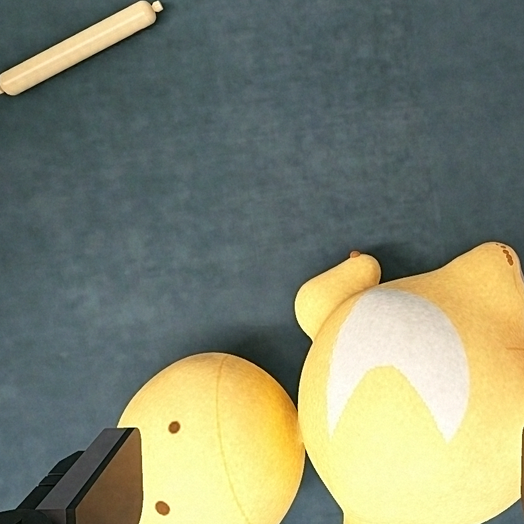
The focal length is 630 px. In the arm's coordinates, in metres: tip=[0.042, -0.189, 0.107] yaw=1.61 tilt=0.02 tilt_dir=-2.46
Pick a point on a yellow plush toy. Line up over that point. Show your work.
Yellow plush toy: pixel (463, 383)
Where the gripper would land: (331, 334)
Gap right in the picture ≈ 0.050 m
Gap up in the picture ≈ -0.011 m
Picture right, in the arm's axes = (cos(yaw), sin(yaw)) = (cos(1.61), sin(1.61)) = (-0.039, 0.999)
Picture up, in the arm's axes = (-sin(yaw), cos(yaw)) = (-0.999, -0.039)
Move = gap right × picture right + gap up × picture up = 0.050 × (-0.039, 0.999) + (-0.011) × (-0.999, -0.039) = (0.009, 0.050) m
Target = tip + move = (0.042, -0.189) + (0.009, 0.050) = (0.051, -0.139) m
Length of the move = √(0.009² + 0.050²) = 0.051 m
Lined up to begin with (within 0.02 m)? 0.051 ≥ 0.02, so no
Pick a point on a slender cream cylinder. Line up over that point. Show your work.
Slender cream cylinder: pixel (41, 65)
Where the gripper would land: (331, 334)
Gap right in the picture ≈ -0.148 m
Gap up in the picture ≈ 0.126 m
Picture right, in the arm's axes = (cos(yaw), sin(yaw)) = (cos(1.61), sin(1.61)) = (-0.039, 0.999)
Picture up, in the arm's axes = (-sin(yaw), cos(yaw)) = (-0.999, -0.039)
Move = gap right × picture right + gap up × picture up = -0.148 × (-0.039, 0.999) + 0.126 × (-0.999, -0.039) = (-0.120, -0.153) m
Target = tip + move = (0.042, -0.189) + (-0.120, -0.153) = (-0.078, -0.342) m
Length of the move = √((-0.120)² + (-0.153)²) = 0.194 m
Lined up to begin with (within 0.02 m)? 0.194 ≥ 0.02, so no
